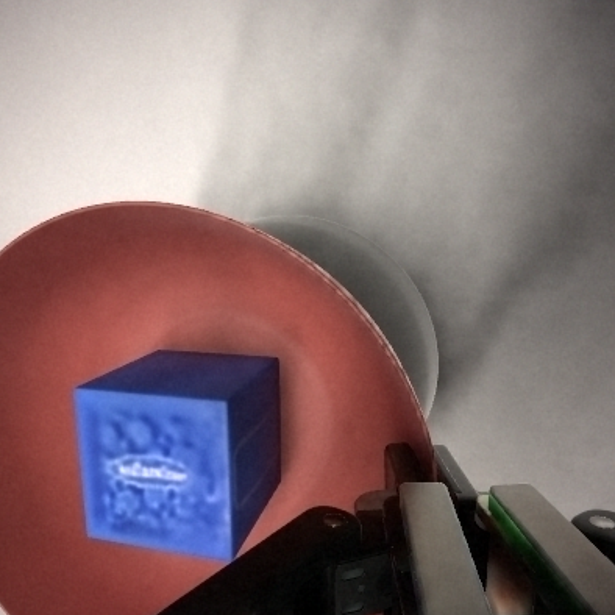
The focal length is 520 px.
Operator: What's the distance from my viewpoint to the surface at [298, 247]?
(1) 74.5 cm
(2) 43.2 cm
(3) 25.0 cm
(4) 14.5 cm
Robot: 3
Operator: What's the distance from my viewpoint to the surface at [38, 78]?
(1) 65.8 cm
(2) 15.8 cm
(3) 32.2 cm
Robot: 3
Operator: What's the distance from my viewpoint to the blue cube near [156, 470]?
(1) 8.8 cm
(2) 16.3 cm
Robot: 2
